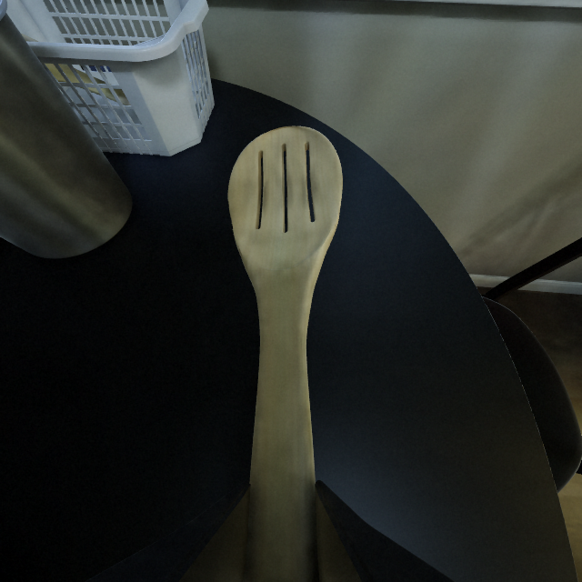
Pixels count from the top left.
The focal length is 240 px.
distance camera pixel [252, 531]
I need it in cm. The range from the camera to pixel [252, 531] is 6.9 cm.
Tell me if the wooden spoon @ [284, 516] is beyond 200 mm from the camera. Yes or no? no
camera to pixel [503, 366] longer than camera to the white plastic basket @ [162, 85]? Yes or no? no
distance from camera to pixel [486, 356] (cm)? Pixel [486, 356] sits 21.7 cm from the camera.
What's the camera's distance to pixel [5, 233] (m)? The range from the camera to pixel [5, 233] is 0.214 m.
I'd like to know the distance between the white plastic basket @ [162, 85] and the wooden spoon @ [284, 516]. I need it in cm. A straight line from the white plastic basket @ [162, 85] to the wooden spoon @ [284, 516] would be 37.5 cm long.
